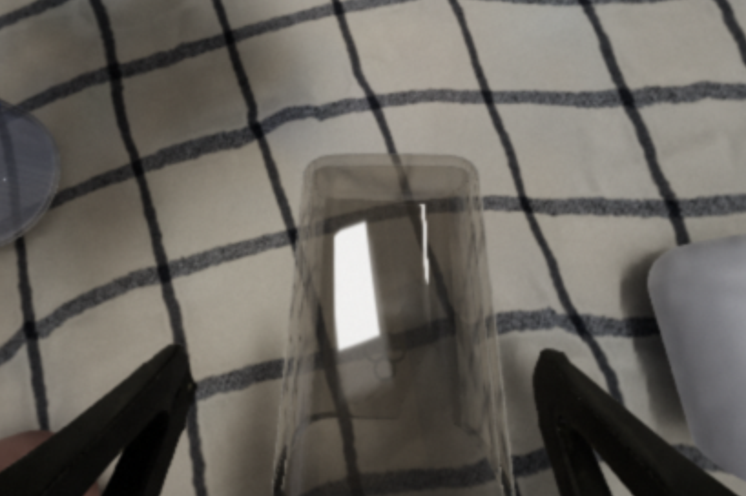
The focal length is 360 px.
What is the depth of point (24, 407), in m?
0.15
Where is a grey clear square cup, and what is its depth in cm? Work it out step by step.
Position in the image: (431, 363)
Opposite edges: (286, 338), (497, 338)
Span in pixels = 497 − 286 = 211 px
True span ≈ 5.6 cm
Distance = focal length × true span ÷ span in pixels = 360 × 5.6 ÷ 211 = 9.6 cm
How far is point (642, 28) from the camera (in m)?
0.17
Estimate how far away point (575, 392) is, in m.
0.08
